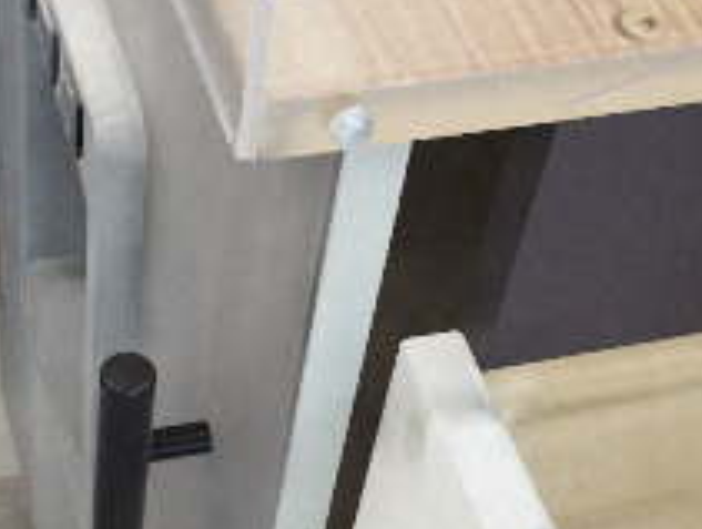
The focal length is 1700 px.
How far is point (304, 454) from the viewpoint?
328mm

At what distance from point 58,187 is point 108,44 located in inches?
5.34

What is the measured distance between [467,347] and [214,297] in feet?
0.237

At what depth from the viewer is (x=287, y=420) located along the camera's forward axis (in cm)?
32.3

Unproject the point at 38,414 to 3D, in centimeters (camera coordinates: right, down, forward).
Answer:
(-12.6, 6.1, 67.9)

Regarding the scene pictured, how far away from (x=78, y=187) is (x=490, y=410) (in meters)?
0.273

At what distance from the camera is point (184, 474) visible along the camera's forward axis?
1.385ft

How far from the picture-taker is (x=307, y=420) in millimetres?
320

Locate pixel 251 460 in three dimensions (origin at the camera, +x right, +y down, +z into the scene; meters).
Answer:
(-0.021, 0.041, 0.355)

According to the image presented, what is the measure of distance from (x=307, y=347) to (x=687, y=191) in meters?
0.071

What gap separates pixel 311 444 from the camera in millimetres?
327

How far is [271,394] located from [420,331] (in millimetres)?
209

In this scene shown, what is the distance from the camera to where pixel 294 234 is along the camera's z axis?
301 millimetres

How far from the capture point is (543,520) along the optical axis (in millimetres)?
290

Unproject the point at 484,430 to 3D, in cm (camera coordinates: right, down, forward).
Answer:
(2.3, 2.9, 30.1)

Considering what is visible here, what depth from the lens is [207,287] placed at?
36.9cm

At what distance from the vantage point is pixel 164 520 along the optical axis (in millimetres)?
456
